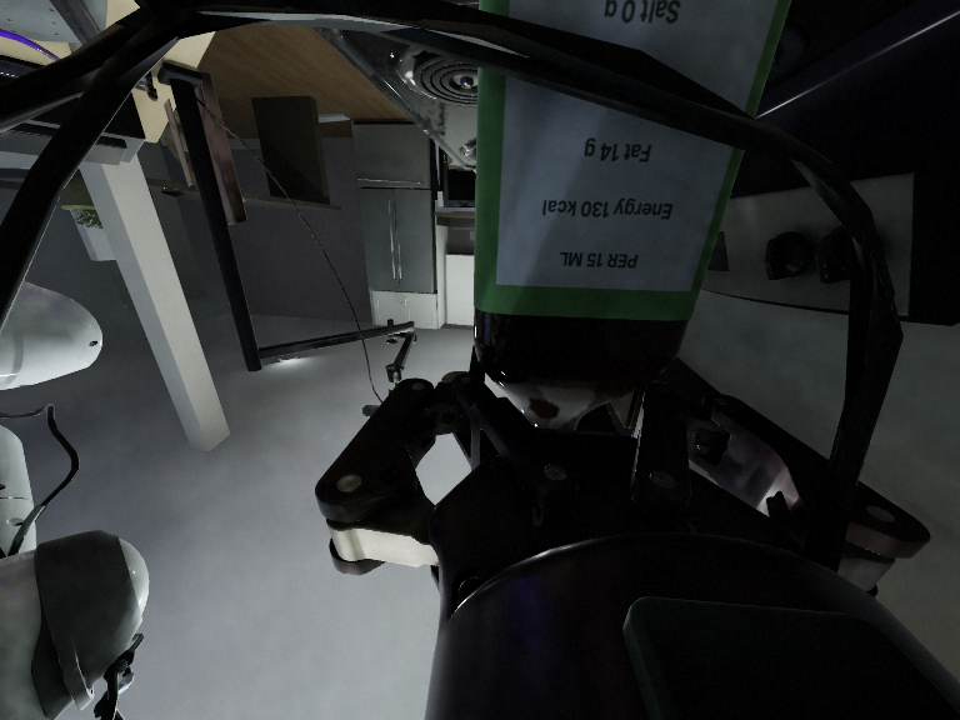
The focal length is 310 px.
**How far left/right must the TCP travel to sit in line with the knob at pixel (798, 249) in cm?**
The lateral offset of the knob at pixel (798, 249) from the gripper fingertips is 33.7 centimeters right.

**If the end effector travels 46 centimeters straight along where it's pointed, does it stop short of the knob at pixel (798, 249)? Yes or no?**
no

